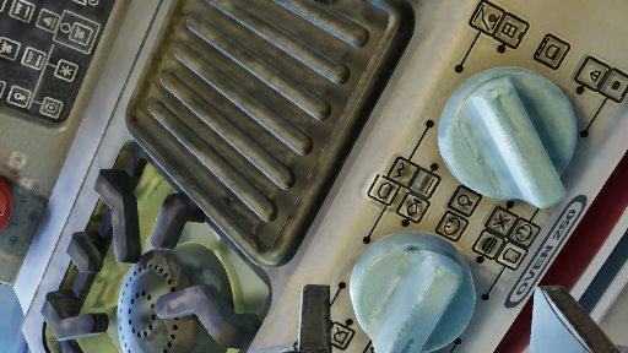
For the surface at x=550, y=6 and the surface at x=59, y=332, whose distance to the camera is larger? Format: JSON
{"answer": "surface at x=59, y=332"}
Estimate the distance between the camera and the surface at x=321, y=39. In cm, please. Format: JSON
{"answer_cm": 22.5}
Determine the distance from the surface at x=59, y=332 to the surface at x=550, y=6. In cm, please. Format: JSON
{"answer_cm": 25.5}
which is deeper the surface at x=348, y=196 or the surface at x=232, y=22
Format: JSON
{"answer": "surface at x=232, y=22"}
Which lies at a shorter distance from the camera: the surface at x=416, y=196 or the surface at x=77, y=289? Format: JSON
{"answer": "surface at x=416, y=196"}
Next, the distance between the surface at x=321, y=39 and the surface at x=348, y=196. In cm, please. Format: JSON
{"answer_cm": 5.8}
